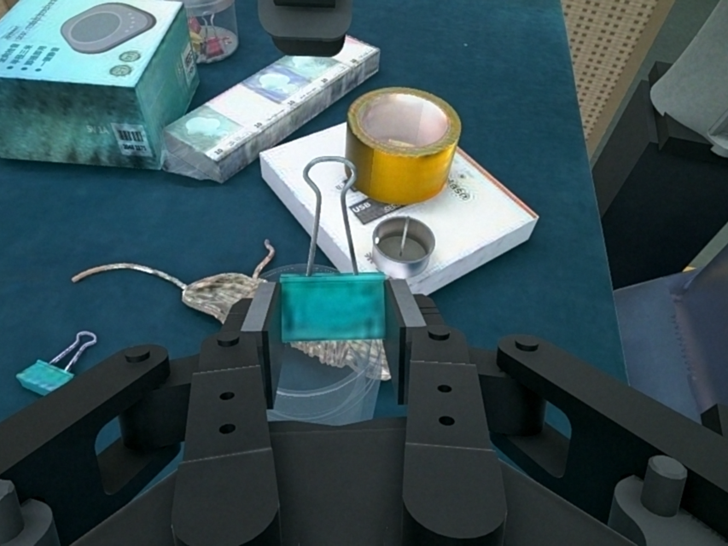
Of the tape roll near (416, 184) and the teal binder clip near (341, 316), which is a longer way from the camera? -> tape roll
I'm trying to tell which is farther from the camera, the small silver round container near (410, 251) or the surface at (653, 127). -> surface at (653, 127)
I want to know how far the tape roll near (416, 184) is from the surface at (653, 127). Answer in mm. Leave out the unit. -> 365
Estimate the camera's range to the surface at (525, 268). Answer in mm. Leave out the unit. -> 463
